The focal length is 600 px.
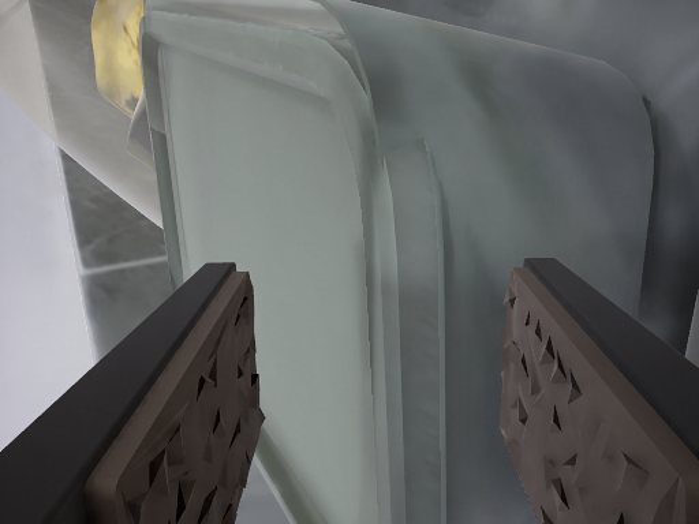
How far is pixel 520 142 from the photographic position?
103mm

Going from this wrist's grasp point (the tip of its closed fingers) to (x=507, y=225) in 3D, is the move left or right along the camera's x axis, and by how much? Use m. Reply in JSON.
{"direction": "right", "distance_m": 0.024}

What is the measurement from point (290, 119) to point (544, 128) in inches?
2.11

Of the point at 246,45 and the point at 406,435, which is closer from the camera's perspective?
the point at 406,435

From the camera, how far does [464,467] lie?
0.381 ft

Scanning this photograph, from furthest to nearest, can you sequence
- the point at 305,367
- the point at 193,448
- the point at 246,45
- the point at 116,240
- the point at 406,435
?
the point at 116,240 → the point at 305,367 → the point at 246,45 → the point at 406,435 → the point at 193,448

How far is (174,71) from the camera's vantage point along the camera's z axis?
226mm

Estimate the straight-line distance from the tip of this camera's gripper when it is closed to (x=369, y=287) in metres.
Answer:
0.017

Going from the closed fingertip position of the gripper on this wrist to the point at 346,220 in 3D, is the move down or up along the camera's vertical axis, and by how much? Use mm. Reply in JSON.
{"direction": "up", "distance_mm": 20}

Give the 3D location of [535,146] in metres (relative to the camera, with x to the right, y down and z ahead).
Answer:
(0.033, -0.020, 0.105)

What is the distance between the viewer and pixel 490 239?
10.4cm

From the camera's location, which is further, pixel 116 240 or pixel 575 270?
pixel 116 240

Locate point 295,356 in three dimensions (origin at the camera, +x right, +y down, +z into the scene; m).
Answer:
(-0.014, 0.025, 0.157)

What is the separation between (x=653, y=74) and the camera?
13.0 centimetres

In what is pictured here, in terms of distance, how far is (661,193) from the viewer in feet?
0.435

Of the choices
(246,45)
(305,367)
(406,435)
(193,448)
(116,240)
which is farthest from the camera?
(116,240)

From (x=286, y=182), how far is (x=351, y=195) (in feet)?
0.111

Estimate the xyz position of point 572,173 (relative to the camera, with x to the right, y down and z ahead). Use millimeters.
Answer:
(42, -16, 111)

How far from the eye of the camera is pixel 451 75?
9.6cm

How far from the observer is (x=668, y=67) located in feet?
0.415

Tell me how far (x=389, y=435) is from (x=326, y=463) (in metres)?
0.055

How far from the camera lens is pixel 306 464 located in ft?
0.546

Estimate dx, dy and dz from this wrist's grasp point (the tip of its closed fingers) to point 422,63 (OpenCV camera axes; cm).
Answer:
(0.7, -4.4, 1.2)

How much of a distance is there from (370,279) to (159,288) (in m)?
0.339

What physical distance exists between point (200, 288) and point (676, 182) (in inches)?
4.26

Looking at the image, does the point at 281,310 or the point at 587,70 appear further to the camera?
the point at 281,310
